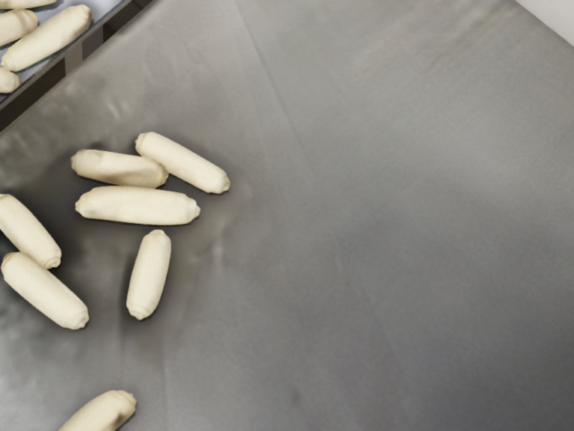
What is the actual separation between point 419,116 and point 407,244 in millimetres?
120

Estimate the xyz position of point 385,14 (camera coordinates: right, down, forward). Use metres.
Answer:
(0.087, -0.177, 1.263)

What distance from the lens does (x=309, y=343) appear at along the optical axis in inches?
44.54

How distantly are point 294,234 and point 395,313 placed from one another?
105 millimetres

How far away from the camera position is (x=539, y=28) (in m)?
1.275

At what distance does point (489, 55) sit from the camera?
49.52 inches

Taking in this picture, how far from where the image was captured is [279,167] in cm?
119.1

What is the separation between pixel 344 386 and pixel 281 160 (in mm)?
201

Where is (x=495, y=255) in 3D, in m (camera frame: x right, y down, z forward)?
(0.173, 0.033, 1.180)

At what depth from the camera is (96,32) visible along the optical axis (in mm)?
1775

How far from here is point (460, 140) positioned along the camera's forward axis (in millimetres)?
1220

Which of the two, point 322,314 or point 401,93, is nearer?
point 322,314

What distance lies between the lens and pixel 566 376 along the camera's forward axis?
1.144 metres

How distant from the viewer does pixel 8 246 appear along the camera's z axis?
3.729 ft

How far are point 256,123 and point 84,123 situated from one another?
144 mm

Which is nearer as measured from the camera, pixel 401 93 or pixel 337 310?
pixel 337 310
